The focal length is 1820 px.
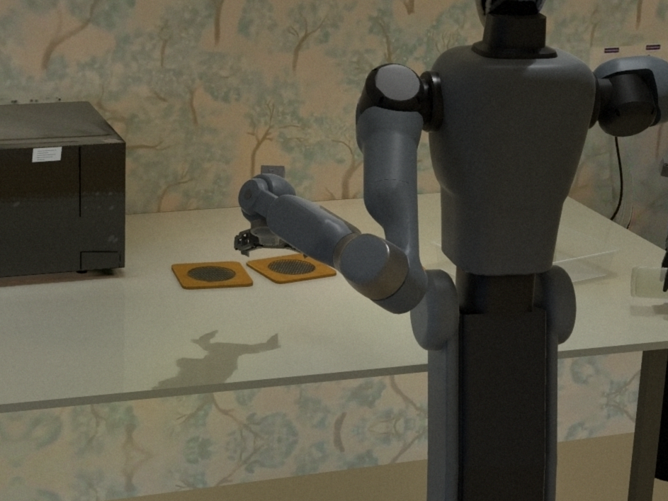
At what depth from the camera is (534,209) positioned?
10.085ft

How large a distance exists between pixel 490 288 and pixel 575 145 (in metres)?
0.287

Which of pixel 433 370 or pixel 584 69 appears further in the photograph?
pixel 433 370

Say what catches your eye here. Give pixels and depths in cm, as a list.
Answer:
- wooden coaster (303, 271): 377.9 cm
- clear glass (645, 282): 359.8 cm

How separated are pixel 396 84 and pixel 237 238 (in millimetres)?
504

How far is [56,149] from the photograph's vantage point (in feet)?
11.725

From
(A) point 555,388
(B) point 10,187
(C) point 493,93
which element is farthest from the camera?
(B) point 10,187

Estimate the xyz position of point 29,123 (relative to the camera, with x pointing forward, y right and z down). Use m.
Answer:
(3.731, -0.624, -0.260)

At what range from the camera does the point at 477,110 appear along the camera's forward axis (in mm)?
2990

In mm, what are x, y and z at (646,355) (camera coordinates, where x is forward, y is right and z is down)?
(3893, 668, 224)

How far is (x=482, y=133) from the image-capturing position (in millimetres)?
3003

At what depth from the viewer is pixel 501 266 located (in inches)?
122.13

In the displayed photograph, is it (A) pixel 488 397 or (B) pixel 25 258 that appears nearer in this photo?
(A) pixel 488 397

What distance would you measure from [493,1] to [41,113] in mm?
1191

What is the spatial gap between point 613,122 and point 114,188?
1.065 metres

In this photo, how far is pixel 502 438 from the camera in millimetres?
3175

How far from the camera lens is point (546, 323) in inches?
125.56

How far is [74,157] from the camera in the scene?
3593 mm
